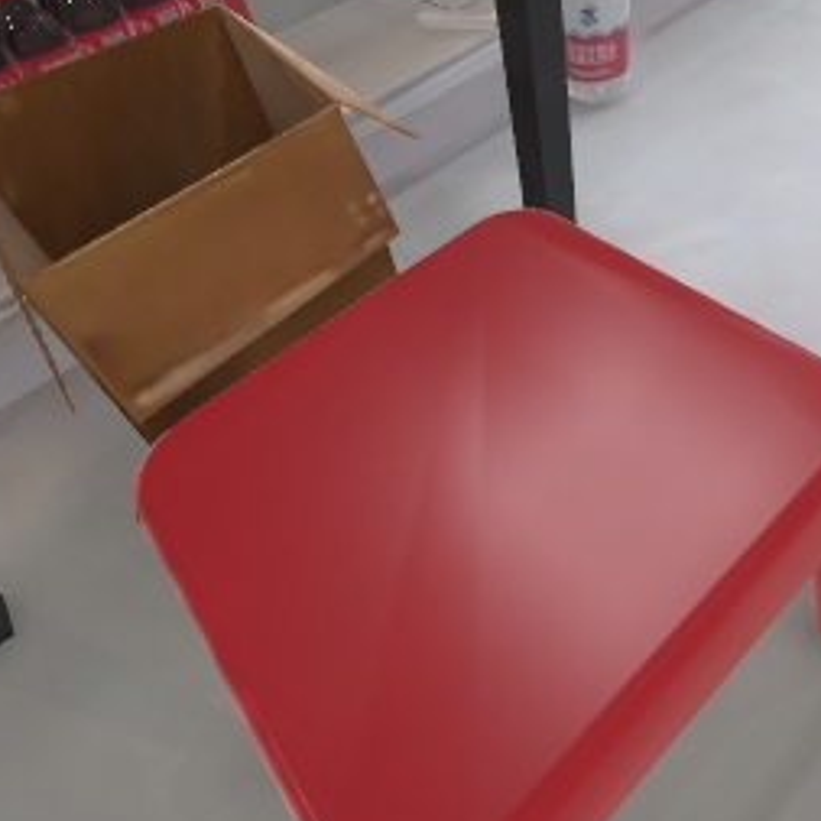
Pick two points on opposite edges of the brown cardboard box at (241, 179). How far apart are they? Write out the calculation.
Physical size ~ 27.8 cm
Edge pixels: (13, 294), (382, 110)
Apparent size = sqrt((382 - 13)**2 + (294 - 110)**2) = 412 px
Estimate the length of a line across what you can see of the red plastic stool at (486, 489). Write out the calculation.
Physical size ~ 25.0 cm
Edge pixels: (360, 299), (662, 752)
Apparent size = sqrt((662 - 360)**2 + (752 - 299)**2) = 544 px
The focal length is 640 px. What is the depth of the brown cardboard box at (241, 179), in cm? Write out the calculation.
Depth = focal length * physical size / apparent size = 640 * 27.8 / 412 = 43.2 cm
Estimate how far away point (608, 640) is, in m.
0.224
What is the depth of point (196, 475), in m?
0.299
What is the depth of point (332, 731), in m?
0.219
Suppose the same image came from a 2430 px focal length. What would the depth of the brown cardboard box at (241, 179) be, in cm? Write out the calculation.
Depth = focal length * physical size / apparent size = 2430 * 27.8 / 412 = 164.0 cm
